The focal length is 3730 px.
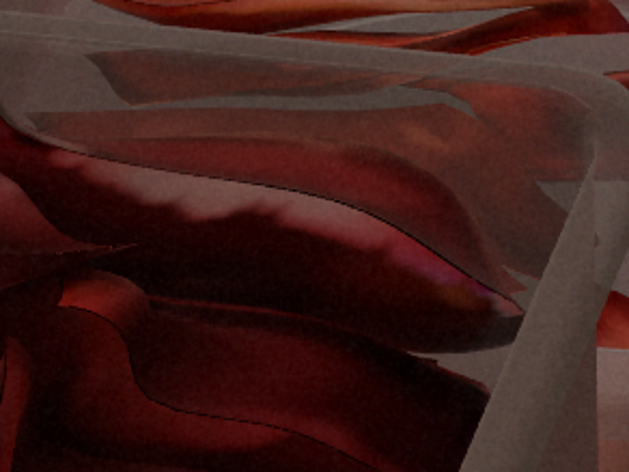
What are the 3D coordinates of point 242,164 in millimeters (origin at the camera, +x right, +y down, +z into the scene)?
(-11, -11, 556)

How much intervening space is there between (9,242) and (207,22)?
1.300 ft

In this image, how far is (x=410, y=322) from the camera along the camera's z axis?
54.7cm

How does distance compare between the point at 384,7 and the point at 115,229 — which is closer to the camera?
the point at 115,229

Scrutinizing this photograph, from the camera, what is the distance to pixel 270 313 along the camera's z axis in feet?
1.822

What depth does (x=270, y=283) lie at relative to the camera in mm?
551

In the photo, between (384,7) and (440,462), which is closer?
(440,462)

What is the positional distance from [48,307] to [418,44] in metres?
0.398

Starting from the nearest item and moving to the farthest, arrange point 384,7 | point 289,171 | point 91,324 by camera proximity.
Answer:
point 91,324 < point 289,171 < point 384,7

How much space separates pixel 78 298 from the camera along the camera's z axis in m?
0.515

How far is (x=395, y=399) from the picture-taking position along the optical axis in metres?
0.538

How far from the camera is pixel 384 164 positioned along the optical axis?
1.833 feet

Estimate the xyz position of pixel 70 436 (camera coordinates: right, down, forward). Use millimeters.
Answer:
(-35, 29, 535)

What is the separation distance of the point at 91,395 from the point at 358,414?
0.038 m

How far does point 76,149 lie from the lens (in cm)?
56.2

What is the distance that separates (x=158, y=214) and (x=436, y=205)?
4.1cm

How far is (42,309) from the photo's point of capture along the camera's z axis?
530mm
